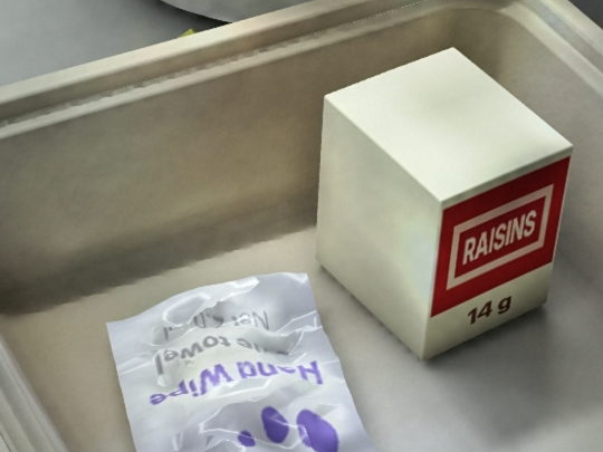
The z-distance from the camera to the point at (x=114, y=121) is 32 centimetres.
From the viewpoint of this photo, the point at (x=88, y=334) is 32 centimetres away.
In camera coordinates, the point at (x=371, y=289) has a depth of 32 centimetres.
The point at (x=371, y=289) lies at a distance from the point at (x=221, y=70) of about 5 centimetres.
